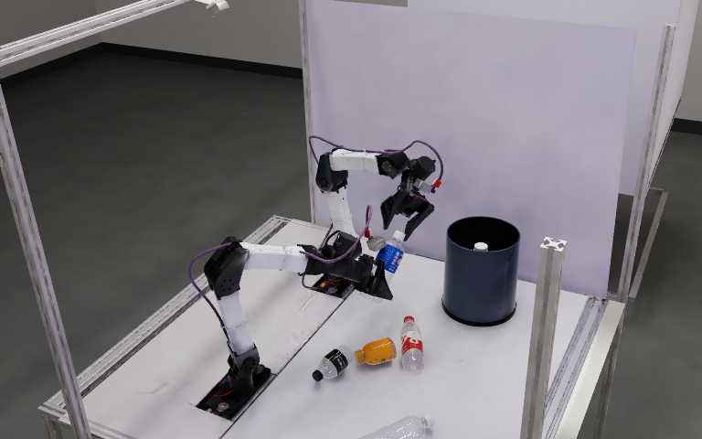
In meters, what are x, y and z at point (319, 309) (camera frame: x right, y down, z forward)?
(-0.100, 0.286, 2.407)

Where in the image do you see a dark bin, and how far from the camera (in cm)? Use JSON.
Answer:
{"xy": [492, 278], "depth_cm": 223.0}

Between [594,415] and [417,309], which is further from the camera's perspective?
[594,415]

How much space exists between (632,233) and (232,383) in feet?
4.254

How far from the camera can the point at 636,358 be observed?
332.4 cm

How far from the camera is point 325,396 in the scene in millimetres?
2056

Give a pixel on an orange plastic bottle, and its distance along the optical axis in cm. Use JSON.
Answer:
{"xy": [373, 355], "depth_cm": 213.0}

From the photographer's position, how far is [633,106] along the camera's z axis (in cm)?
302.6

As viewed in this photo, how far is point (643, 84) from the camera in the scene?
2.972 m

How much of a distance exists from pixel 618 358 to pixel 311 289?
1.568 m

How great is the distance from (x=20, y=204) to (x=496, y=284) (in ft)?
4.326

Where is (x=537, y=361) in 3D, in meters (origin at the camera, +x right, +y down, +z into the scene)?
(0.284, 0.216, 1.152)

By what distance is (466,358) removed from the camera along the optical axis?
2178 mm

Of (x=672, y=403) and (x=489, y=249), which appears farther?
(x=672, y=403)

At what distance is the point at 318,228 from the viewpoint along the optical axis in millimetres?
2870

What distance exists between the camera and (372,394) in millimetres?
2057

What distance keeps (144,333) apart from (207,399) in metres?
0.358

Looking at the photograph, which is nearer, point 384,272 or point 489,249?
point 384,272

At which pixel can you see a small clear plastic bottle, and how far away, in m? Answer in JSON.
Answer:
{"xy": [343, 354], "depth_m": 2.111}

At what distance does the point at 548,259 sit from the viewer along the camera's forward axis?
106.5cm
